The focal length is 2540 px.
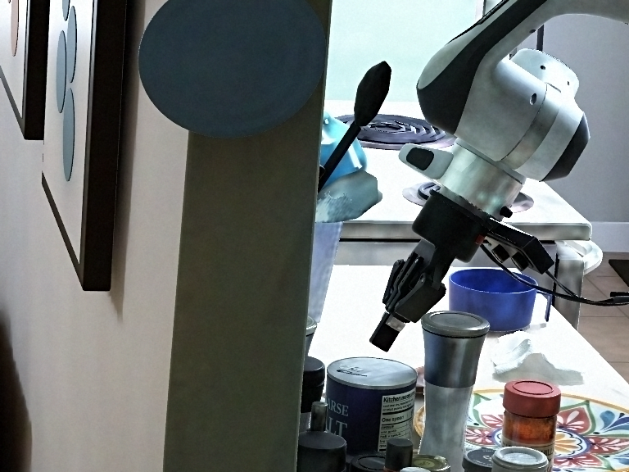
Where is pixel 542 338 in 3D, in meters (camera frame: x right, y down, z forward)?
(0.267, 0.119, 2.974)

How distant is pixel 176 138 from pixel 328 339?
0.99 metres

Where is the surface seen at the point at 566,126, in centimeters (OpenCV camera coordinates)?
(25.8, -11.2, 260.0)

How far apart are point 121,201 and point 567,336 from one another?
90.3 centimetres

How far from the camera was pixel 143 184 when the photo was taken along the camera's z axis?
215.8 centimetres

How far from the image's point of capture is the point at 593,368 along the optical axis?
2.93 metres

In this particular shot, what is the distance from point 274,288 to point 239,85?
0.17 metres

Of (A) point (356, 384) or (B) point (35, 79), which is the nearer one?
(A) point (356, 384)

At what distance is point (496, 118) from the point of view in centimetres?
258.6

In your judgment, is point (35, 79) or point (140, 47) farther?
point (35, 79)

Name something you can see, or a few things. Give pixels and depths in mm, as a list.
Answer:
- black utensil (377, 82): 2758 mm
- white paper towel (510, 352): 2909 mm
- grey utensil (355, 196): 2705 mm

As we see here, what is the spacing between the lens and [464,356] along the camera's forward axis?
2.36 metres

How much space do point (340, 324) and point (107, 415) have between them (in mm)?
705

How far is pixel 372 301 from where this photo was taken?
3121 mm

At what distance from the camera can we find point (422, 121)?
13.370ft

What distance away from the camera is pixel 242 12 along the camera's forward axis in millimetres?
1910

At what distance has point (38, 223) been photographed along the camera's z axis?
3.02 meters

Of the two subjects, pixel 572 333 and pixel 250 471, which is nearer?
pixel 250 471
